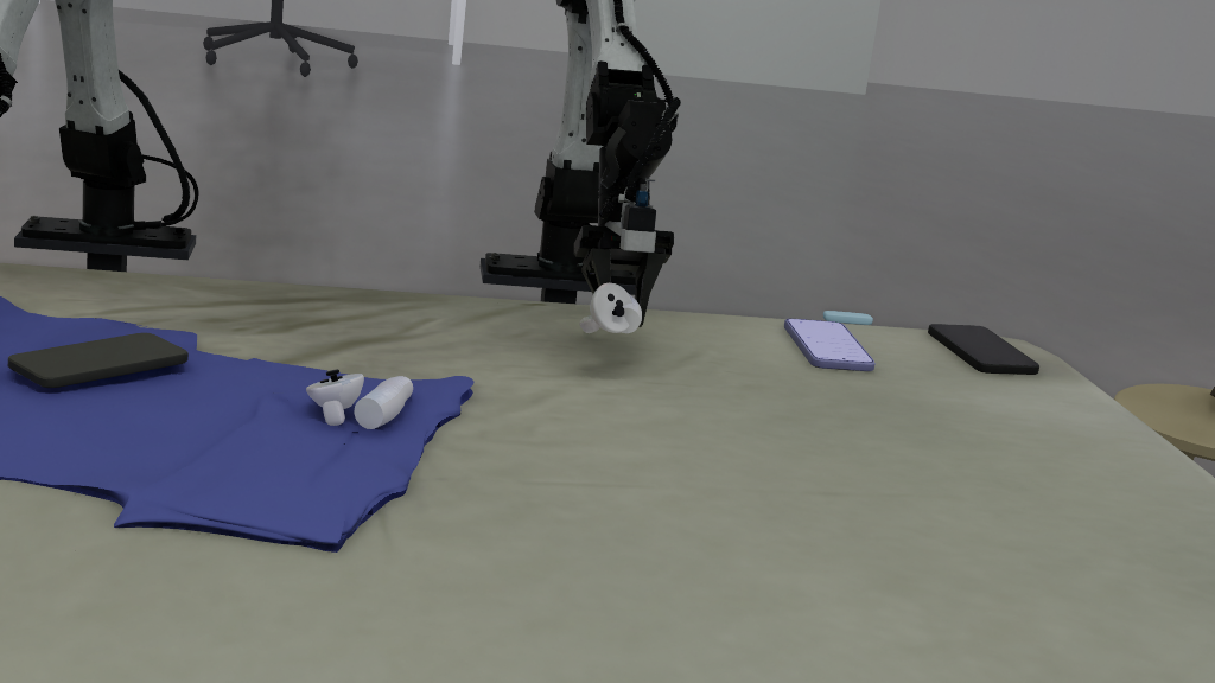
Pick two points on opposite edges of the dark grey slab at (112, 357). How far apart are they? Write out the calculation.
Actual span ~ 16.0 cm
Endpoints: (19, 373), (178, 346)
Apparent span = sqrt((178 - 19)**2 + (373 - 346)**2) = 161 px
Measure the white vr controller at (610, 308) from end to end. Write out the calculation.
Actual span ~ 5.3 cm
Endpoints: (610, 283), (610, 331)
Apparent span = 331 - 283 = 48 px
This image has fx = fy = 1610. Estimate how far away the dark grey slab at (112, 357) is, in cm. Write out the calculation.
Depth = focal length * actual span / apparent span = 1610 * 16.0 / 161 = 160.0 cm
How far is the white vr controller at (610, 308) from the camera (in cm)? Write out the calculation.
Depth = focal length * actual span / apparent span = 1610 * 5.3 / 48 = 177.8 cm
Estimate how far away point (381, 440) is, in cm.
146.6
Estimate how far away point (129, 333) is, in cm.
166.8
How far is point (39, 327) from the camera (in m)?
1.676
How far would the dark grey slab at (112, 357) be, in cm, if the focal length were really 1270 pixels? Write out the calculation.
Depth = focal length * actual span / apparent span = 1270 * 16.0 / 161 = 126.2 cm
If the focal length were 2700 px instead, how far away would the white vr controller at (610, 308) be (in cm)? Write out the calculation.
Depth = focal length * actual span / apparent span = 2700 * 5.3 / 48 = 298.1 cm
